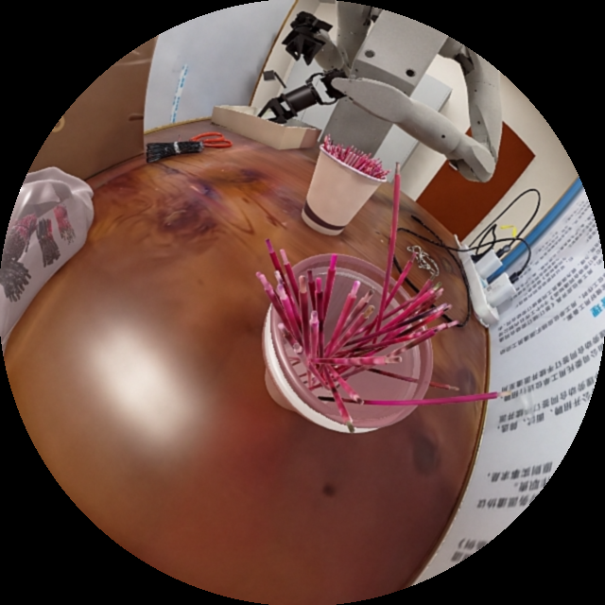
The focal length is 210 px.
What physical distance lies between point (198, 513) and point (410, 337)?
14.1 centimetres

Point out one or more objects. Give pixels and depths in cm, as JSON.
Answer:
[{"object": "thin pink stick", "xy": [376, 403], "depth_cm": 6.8}, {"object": "cardboard box tray", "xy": [275, 135], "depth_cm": 33.1}, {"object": "white paper cup", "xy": [324, 208], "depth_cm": 19.5}, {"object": "pink wires", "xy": [314, 361], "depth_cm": 7.2}, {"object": "white power strip", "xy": [491, 313], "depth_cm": 24.2}, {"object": "white usb charger", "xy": [498, 293], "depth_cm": 23.1}]

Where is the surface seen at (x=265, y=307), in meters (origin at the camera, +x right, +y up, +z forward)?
(-0.027, -0.004, 0.149)

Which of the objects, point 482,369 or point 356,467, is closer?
point 356,467

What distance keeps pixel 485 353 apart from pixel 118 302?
44.0 cm

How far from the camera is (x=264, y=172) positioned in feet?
0.879

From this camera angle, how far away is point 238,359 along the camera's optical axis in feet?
0.402

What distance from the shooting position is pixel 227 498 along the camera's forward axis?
0.241 feet

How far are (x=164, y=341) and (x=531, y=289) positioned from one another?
466 mm

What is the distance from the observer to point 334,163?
155 mm

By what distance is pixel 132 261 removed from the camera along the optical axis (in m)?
0.127

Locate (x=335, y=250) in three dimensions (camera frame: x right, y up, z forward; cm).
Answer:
(3.4, 5.5, 21.4)

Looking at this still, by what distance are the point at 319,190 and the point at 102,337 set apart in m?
0.220

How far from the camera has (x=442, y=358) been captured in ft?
0.615

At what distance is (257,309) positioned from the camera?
14.6cm

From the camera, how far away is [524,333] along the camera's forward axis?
0.564 feet

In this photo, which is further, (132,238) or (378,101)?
(378,101)

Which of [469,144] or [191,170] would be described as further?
[469,144]
